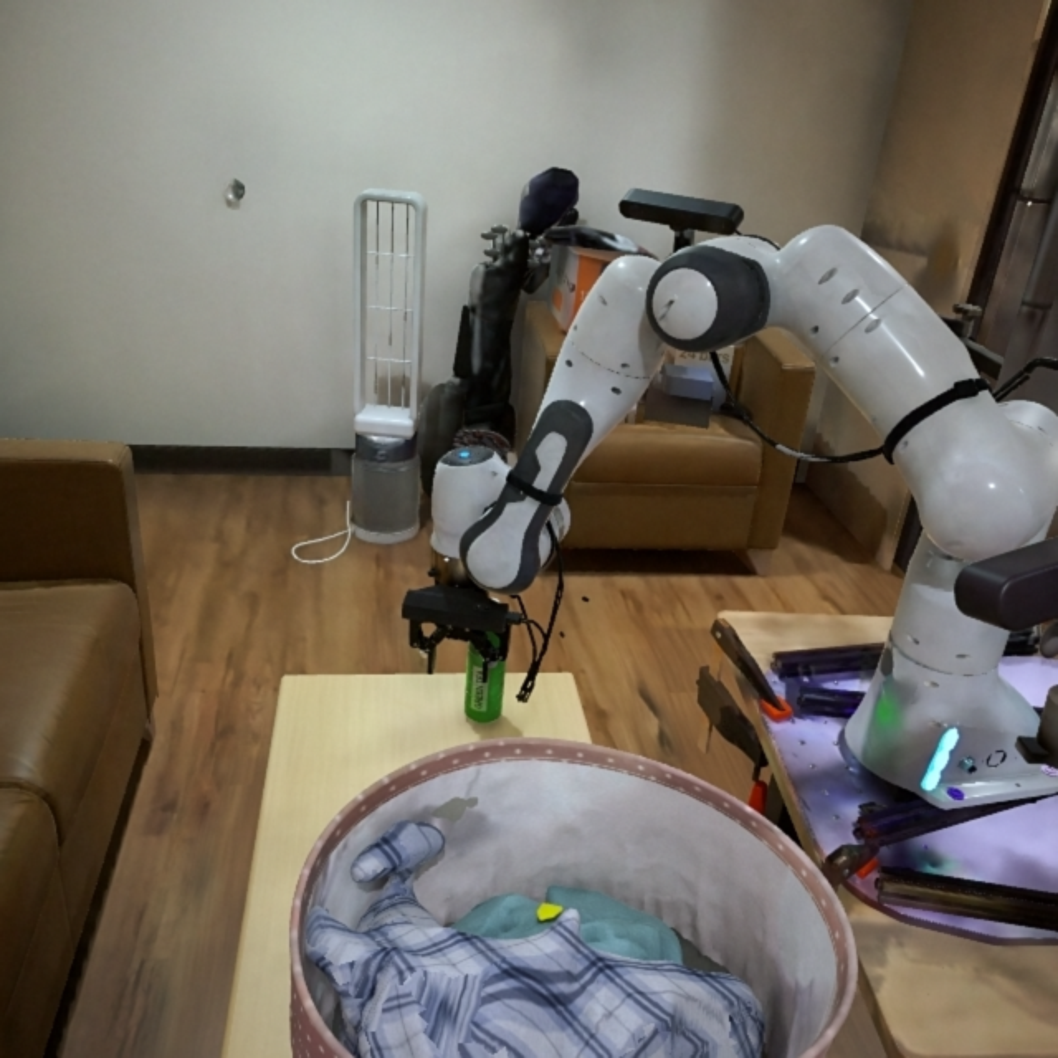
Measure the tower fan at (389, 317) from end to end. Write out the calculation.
True size ≈ 102.3 cm
Endpoints: (387, 543), (391, 190)
Apparent size = sqrt((391 - 387)^2 + (543 - 190)^2) = 353 px
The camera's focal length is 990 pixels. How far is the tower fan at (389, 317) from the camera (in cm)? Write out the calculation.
Depth = focal length * true size / apparent size = 990 * 102.3 / 353 = 286.9 cm
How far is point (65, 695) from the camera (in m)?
1.560
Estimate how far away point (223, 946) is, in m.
1.703
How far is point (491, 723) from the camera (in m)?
1.597
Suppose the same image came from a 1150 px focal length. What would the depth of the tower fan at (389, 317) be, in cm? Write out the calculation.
Depth = focal length * true size / apparent size = 1150 * 102.3 / 353 = 333.3 cm
